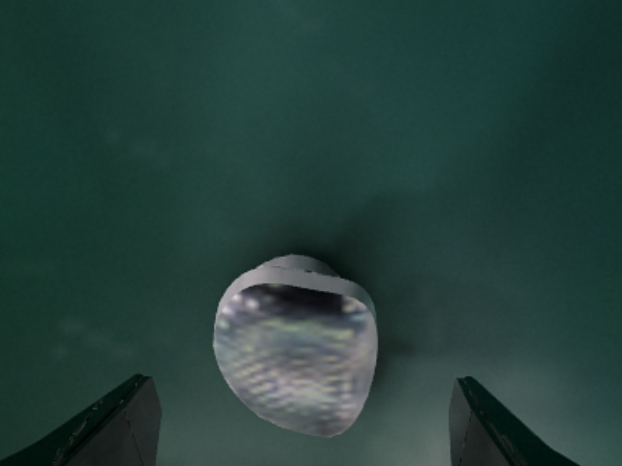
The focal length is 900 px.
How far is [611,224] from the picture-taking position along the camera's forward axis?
0.481 ft

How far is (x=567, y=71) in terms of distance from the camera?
0.125 meters

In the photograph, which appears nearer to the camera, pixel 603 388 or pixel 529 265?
pixel 529 265

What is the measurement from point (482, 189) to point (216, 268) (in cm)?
4.9

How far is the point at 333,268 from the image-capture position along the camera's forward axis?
0.158 metres

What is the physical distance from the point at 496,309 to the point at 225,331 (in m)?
0.055

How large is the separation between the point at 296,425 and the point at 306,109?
58 millimetres

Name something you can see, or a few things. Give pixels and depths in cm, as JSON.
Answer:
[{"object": "white rounded shell", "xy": [292, 318], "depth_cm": 13.3}]

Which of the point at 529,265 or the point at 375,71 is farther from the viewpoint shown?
the point at 529,265

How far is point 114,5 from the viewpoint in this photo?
0.399ft

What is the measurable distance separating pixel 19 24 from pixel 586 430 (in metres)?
0.140

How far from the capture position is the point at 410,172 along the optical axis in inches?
5.54

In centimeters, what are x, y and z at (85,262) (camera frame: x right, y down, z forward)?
(-4.0, 0.5, 16.0)

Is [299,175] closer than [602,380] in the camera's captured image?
Yes

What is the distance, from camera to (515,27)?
0.121 metres

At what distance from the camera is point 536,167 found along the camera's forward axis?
0.139m

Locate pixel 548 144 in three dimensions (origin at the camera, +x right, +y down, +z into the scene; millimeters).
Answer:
(36, -13, 135)

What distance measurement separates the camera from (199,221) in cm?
15.1
